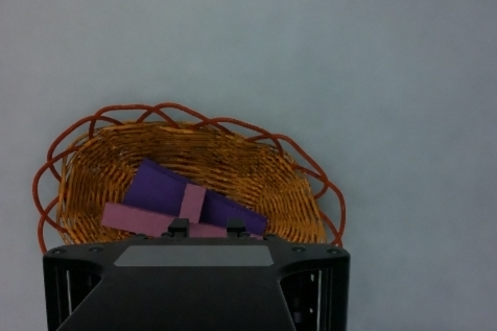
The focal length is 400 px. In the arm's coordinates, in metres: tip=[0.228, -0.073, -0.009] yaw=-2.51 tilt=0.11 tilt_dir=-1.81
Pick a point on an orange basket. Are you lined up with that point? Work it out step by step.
Orange basket: at (271, 175)
Going straight down, the gripper lands at: (204, 218)
Gap right in the picture ≈ 0.043 m
Gap up in the picture ≈ 0.027 m
Picture right, in the arm's axes = (cos(yaw), sin(yaw)) = (cos(-2.51), sin(-2.51)) = (-0.807, -0.590)
Picture up, in the arm's axes = (-sin(yaw), cos(yaw)) = (0.590, -0.807)
Move = gap right · picture right + gap up · picture up = 0.043 · (-0.807, -0.590) + 0.027 · (0.590, -0.807) = (-0.019, -0.047) m
Goal = tip + move = (0.228, -0.073) + (-0.019, -0.047) = (0.209, -0.120) m
Length of the move = √((-0.019)² + (-0.047)²) = 0.051 m
Lined up (within 0.02 m)? 0.051 ≥ 0.02, so no
